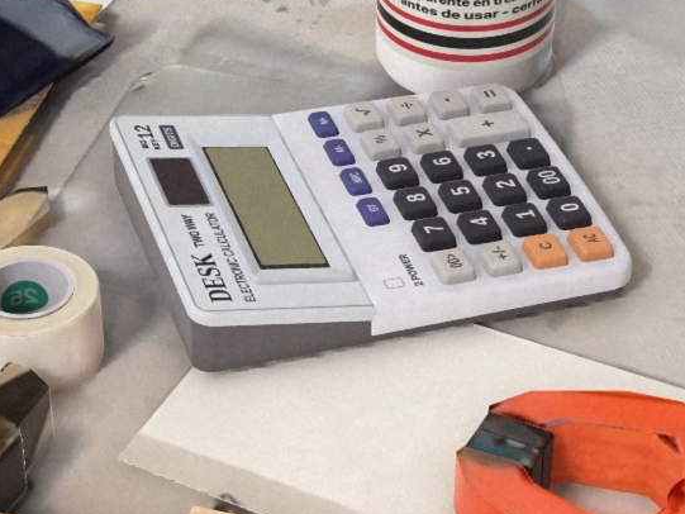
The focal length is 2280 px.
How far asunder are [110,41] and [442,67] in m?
0.117

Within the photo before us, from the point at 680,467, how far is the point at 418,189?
0.146 metres

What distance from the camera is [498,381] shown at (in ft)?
2.155

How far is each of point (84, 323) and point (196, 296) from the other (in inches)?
1.30

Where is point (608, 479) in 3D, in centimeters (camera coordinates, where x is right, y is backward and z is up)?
(7.2, -61.8, -6.0)

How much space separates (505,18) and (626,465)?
0.636 feet

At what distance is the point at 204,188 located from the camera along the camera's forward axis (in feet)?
2.286

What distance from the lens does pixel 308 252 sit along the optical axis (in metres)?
0.677

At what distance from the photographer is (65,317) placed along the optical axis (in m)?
0.644

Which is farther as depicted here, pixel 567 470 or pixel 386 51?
pixel 386 51

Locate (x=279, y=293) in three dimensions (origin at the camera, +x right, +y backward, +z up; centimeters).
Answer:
(-1.8, -65.7, -1.0)

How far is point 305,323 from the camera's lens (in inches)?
25.81

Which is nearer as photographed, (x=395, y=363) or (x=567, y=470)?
(x=567, y=470)

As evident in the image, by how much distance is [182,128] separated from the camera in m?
0.724

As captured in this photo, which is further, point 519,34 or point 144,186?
point 519,34

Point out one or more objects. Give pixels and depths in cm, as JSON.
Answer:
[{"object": "small white tape roll", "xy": [32, 288], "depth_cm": 67.0}, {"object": "white calculator", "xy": [270, 286], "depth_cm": 65.9}]

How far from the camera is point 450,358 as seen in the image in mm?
665

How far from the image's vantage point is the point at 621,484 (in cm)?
61.8
